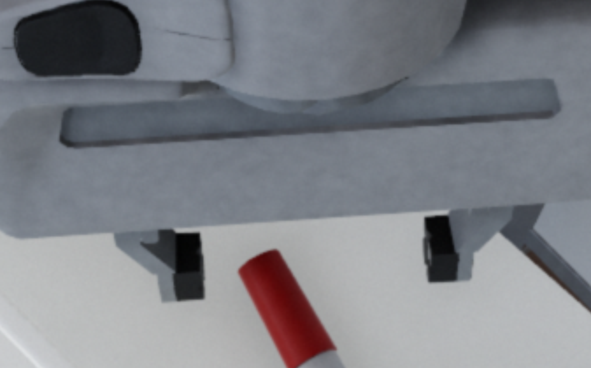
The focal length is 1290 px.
closer to viewer pixel <281, 344> vs pixel <170, 186> - Pixel <170, 186>
farther from lens, pixel <279, 268> or pixel <534, 35> - Pixel <279, 268>
depth at pixel <279, 90> - 32.5 centimetres
pixel <307, 81> camera range - 32.2 centimetres
pixel <491, 95> distance from lens - 36.8 centimetres
